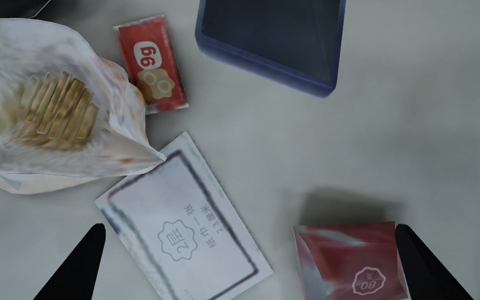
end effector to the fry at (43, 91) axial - 18.0 cm.
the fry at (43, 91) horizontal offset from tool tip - Left 17.1 cm.
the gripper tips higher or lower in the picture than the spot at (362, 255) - Higher.
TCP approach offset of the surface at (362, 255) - 10.1 cm.
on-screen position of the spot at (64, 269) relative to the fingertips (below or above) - Below.
